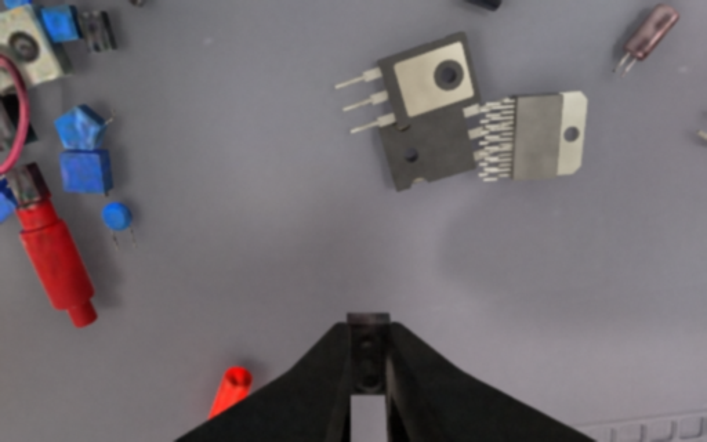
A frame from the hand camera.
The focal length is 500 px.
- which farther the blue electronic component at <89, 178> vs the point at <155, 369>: the point at <155, 369>
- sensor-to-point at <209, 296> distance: 5.5 in
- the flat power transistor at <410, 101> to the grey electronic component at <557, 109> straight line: 1.3 in
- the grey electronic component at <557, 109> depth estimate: 4.5 in
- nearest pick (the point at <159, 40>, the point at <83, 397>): the point at <159, 40>
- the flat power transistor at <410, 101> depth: 4.5 in
